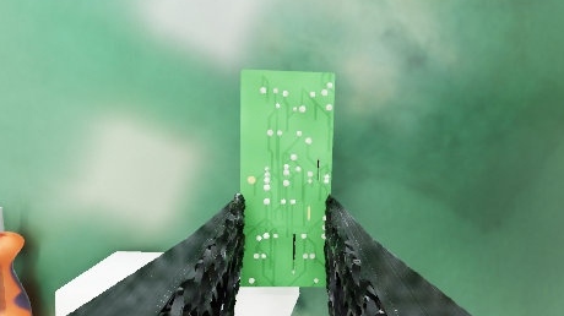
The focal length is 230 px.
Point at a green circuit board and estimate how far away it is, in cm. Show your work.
Location: (296, 98)
Edge pixels: (287, 71), (287, 286)
Apparent size = 286 - 71 = 215 px
Real size ≈ 8.6 cm
Distance = focal length * real size / apparent size = 230 * 8.6 / 215 = 9.2 cm
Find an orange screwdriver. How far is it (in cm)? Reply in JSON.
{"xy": [0, 312], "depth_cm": 14.1}
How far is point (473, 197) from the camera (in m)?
0.17
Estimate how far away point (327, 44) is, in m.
0.16
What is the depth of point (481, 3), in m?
0.16
